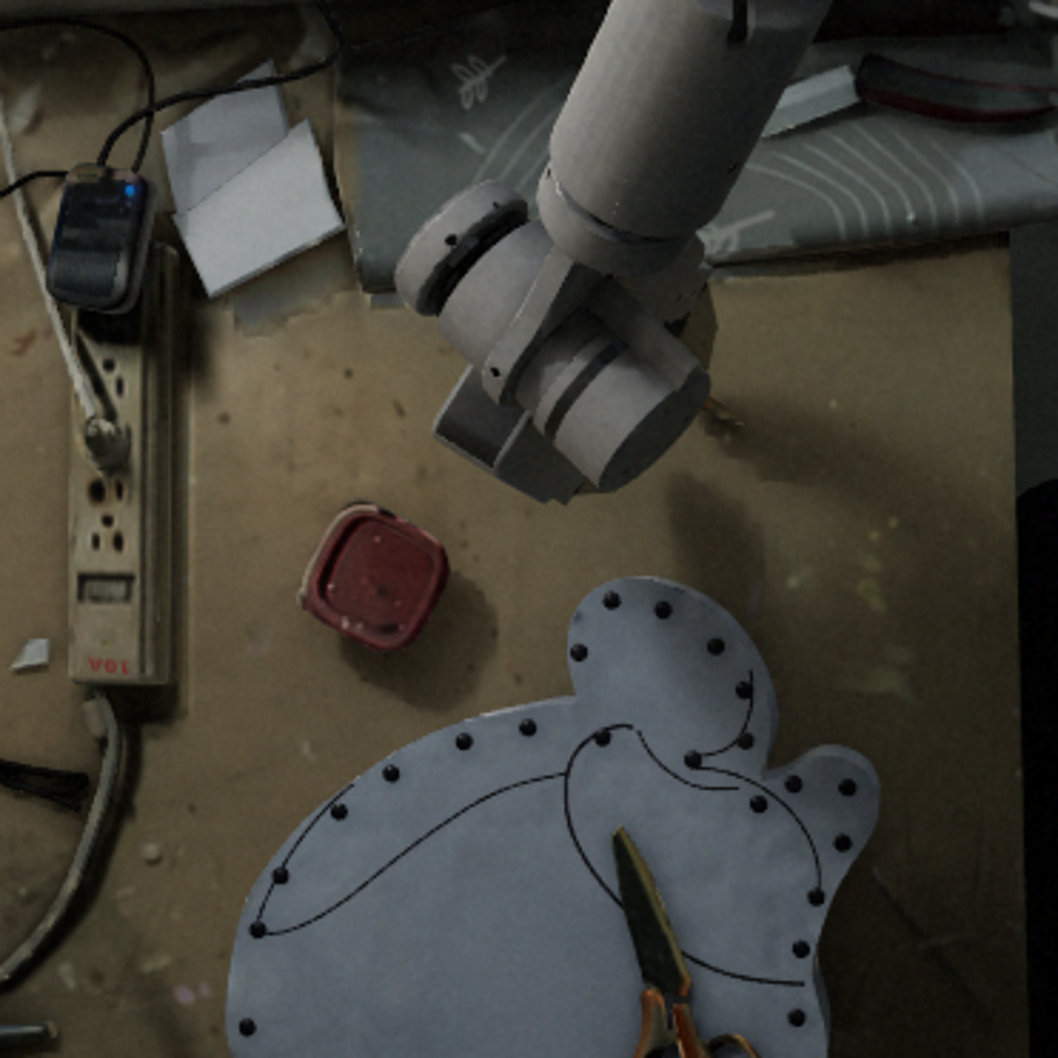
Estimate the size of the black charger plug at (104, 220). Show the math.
Physical size ≈ 8.0 cm
Opposite edges: (87, 307), (115, 168)
Size in pixels = √((115 - 87)² + (307 - 168)²) = 142 px
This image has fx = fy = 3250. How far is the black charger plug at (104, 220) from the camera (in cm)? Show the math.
Depth = focal length · physical size / size in pixels = 3250 · 8.0 / 142 = 183.1 cm
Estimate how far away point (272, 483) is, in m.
1.879
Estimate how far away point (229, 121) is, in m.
1.884
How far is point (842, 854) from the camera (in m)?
1.731
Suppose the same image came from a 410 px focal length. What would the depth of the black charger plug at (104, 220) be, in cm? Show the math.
Depth = focal length · physical size / size in pixels = 410 · 8.0 / 142 = 23.1 cm
